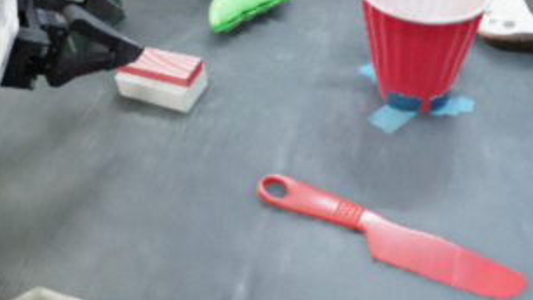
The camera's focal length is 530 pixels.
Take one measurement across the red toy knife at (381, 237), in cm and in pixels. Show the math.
Real size ≈ 19.3 cm
Endpoints: (257, 188), (518, 292)
Apparent size = sqrt((518 - 257)^2 + (292 - 188)^2) = 281 px
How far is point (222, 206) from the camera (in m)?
0.369
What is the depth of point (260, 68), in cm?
45.7
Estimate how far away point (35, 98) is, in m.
0.451
